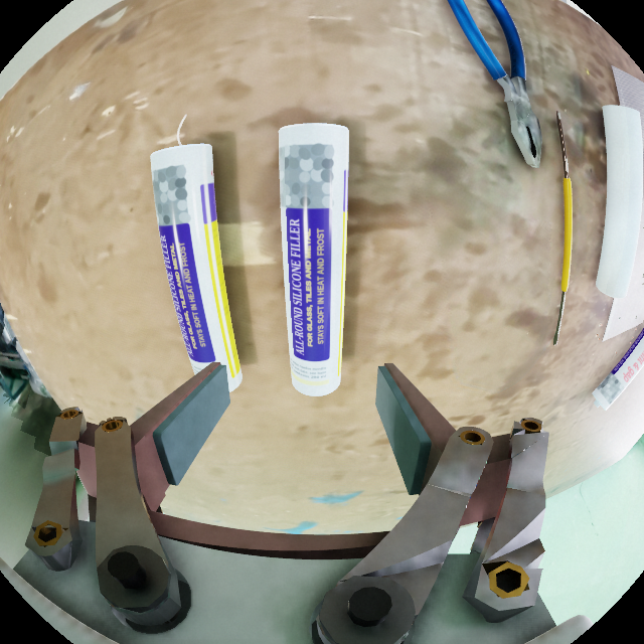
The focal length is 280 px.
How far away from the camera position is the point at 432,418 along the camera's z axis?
2.83 inches

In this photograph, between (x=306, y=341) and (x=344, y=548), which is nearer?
(x=344, y=548)

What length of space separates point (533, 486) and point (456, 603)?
0.089ft

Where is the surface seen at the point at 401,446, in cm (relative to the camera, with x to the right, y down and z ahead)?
(2.4, 3.8, 7.8)

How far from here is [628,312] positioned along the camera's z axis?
0.250m

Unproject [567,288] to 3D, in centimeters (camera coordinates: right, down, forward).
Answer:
(27.6, -3.8, 23.0)

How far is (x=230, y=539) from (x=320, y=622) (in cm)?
2.2

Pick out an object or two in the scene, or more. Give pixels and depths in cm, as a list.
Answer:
- yellow handled metal rod (568, 193): 17.8 cm
- sealant tube (631, 366): 26.8 cm
- plain white tube (623, 224): 15.8 cm
- blue handled pliers (523, 112): 14.4 cm

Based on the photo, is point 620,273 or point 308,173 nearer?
point 308,173

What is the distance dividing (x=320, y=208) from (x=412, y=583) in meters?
0.178

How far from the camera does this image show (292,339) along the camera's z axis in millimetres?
228

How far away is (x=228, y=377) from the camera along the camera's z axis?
249 mm

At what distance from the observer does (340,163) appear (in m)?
0.158

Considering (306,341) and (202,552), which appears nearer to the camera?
(202,552)

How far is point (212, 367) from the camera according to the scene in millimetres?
113

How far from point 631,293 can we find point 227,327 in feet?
1.800

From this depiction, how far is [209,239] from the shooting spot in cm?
18.9

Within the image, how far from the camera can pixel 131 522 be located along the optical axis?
2.8cm
